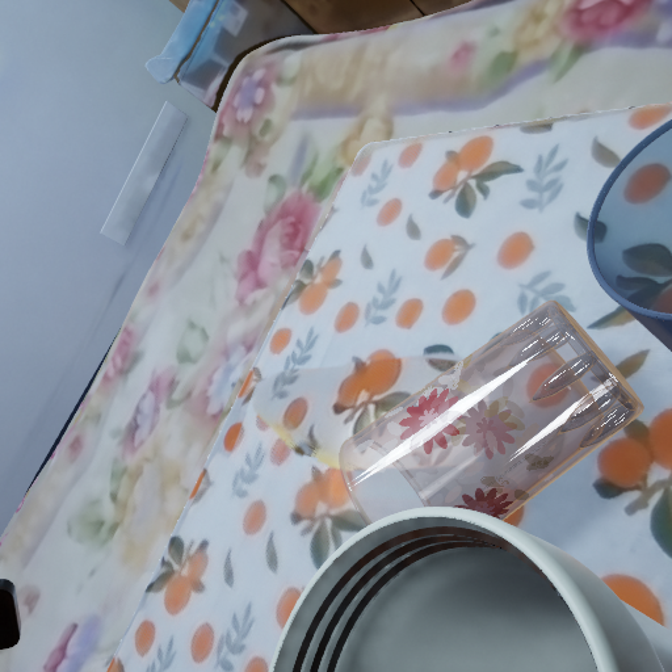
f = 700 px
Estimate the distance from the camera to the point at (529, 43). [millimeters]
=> 844
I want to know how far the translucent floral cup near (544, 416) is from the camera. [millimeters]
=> 245
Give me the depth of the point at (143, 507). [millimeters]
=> 1051
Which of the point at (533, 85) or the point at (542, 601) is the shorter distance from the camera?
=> point at (542, 601)
